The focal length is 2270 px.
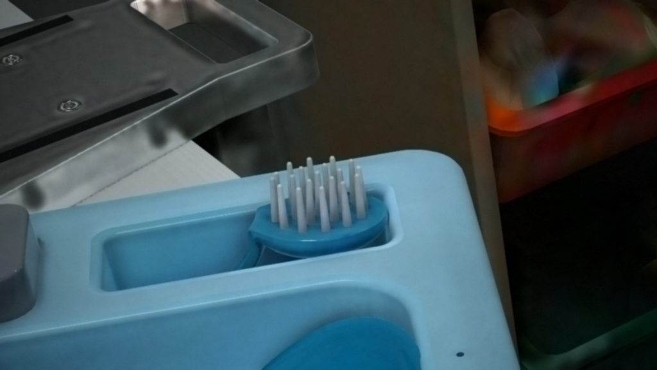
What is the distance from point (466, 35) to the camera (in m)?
1.50

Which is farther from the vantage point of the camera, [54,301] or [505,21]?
[505,21]

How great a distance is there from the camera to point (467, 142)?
153.7 cm

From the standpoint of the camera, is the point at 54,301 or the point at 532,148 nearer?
the point at 54,301

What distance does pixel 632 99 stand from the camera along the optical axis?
5.300 ft

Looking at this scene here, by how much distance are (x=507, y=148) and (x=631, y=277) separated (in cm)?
30.4

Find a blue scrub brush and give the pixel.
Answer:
[333,230]

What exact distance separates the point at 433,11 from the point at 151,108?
562 mm

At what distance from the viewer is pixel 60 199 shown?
3.104 ft

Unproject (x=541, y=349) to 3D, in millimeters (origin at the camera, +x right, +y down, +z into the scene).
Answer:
(168, 129, 1793)

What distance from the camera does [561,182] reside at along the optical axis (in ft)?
6.25

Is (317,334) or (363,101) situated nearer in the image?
(317,334)

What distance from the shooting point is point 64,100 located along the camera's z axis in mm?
995

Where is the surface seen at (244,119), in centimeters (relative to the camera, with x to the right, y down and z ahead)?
(-3.7, -2.9, 101.4)

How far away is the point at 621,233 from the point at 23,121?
96.8 centimetres

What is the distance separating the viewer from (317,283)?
2.208 feet

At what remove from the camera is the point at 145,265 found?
72.5 centimetres

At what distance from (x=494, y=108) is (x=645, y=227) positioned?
0.37 meters
